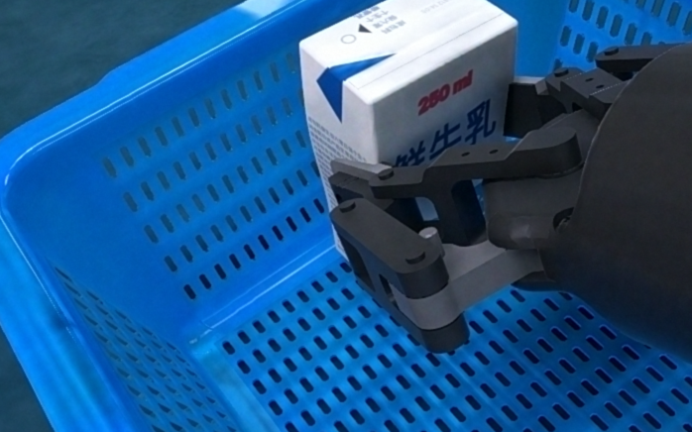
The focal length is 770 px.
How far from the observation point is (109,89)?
0.894 feet

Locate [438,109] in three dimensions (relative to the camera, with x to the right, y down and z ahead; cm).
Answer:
(3.1, -3.5, 25.6)

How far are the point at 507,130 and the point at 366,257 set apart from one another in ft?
0.367

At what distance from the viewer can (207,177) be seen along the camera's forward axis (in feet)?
0.982

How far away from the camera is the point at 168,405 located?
23.5cm

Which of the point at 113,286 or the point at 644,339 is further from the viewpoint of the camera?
the point at 113,286

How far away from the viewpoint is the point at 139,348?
0.853ft

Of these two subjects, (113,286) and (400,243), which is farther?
(113,286)

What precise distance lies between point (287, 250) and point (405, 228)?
14.4cm

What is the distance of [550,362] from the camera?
290 millimetres

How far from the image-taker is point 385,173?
0.765 ft

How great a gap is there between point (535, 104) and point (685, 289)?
13.5 cm

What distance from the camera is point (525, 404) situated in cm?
28.5

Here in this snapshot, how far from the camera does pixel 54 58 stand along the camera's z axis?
18.39 inches

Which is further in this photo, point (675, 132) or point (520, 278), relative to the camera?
point (520, 278)

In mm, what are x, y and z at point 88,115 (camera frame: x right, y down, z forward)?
(-85, -33, 266)
